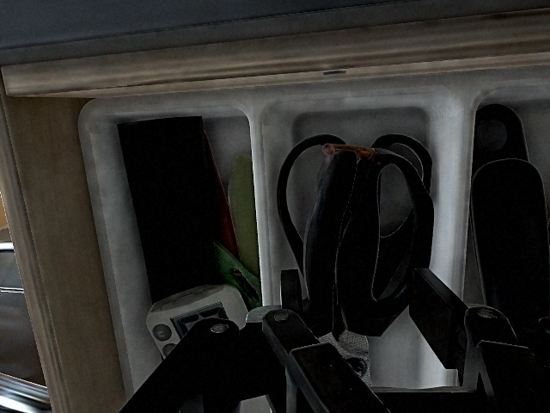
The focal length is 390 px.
Determine whether the spot at column 456, row 151 is positioned farther from the camera than the black kitchen scissors @ column 360, row 265.
[A] Yes [B] No
Answer:
B
How far apart are the black knife guard @ column 155, row 182 and the spot at column 205, row 37 in real space, point to point?
[A] 12 cm [B] 8 cm
Answer:
A
Length of the straight line joining the spot at column 215, row 35 and the black kitchen scissors @ column 360, row 265?
[A] 63 cm [B] 136 cm [C] 29 cm [D] 13 cm
Answer:
D
Work out how far the black knife guard @ column 155, row 182 is from the camera's viewpoint.
[A] 41 cm [B] 76 cm [C] 23 cm [D] 12 cm
Answer:
C
Depth reading at the spot at column 351, row 391?
[A] 8 cm [B] 16 cm [C] 32 cm [D] 4 cm
Answer:
A
how far away is the spot at column 27, row 55 from the camera in this shot
[A] 7 cm [B] 68 cm [C] 14 cm [D] 31 cm
Answer:
C
So how far away from us is the spot at column 174, row 406 in this picture?
[A] 4 cm [B] 8 cm
Answer:
B
Is the spot at column 205, row 37 or is the spot at column 106, row 249 the farther one from the camera?
[A] the spot at column 205, row 37 [B] the spot at column 106, row 249
Answer:
B
